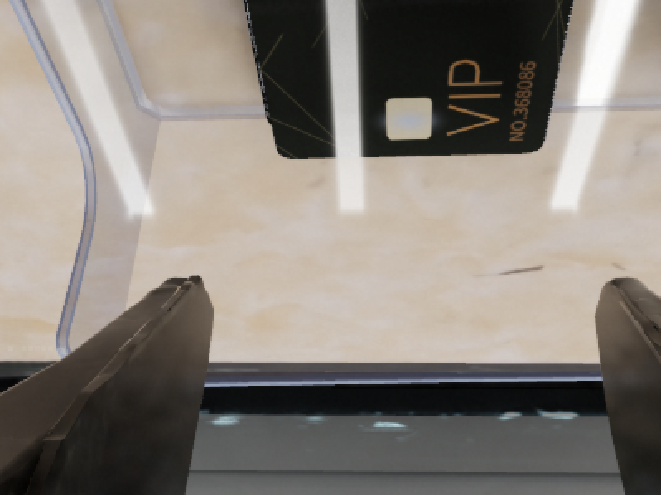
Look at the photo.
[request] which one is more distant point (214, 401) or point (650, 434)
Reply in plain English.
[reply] I'd go with point (214, 401).
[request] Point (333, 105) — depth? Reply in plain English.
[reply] Depth: 0.165 meters.
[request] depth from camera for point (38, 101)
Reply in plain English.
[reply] 0.190 meters or so.
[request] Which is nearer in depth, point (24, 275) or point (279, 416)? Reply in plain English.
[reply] Point (24, 275) is in front.
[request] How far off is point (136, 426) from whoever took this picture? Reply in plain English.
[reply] Roughly 0.112 meters.
